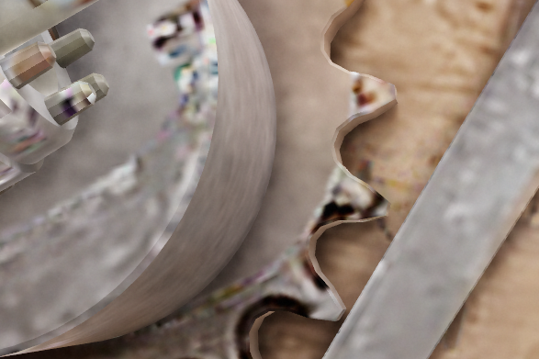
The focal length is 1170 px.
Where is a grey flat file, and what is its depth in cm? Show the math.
Position in the image: (401, 314)
Opposite edges: (377, 265), (457, 313)
Apparent size = √((457 − 377)² + (313 − 265)²) = 93 px
Actual size ≈ 2.1 cm
Distance from the camera = focal length × actual size / apparent size = 1170 × 2.1 / 93 = 26.4 cm
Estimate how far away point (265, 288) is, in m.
0.26
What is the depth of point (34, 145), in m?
0.18
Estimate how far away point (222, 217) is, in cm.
23.4
